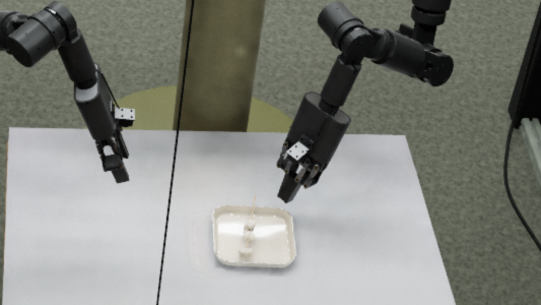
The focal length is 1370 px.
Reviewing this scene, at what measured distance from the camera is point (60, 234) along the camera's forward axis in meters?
2.486

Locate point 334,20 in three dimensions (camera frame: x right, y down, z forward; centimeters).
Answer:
(11.2, -23.1, 240.2)

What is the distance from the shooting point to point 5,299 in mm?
2349

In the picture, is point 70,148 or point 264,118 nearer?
point 70,148

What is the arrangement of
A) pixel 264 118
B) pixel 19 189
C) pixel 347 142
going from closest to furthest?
pixel 19 189, pixel 347 142, pixel 264 118

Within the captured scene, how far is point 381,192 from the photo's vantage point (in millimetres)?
2686

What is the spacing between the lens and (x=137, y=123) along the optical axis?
3133 millimetres

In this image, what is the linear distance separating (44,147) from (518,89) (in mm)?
1653

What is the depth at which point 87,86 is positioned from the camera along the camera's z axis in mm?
2252

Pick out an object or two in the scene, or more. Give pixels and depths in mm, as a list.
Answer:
- square tray [266,251]: 2515 mm

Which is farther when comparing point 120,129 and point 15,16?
point 120,129

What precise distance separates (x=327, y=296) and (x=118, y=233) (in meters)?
0.400

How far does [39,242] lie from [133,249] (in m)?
0.170

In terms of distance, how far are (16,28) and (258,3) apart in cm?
58.5

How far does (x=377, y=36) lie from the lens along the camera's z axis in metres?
2.451

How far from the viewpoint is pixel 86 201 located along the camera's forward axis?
100.80 inches

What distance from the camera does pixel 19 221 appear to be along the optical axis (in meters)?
2.499

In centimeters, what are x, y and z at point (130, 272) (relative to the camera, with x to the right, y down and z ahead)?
(-24.9, 21.4, 243.5)
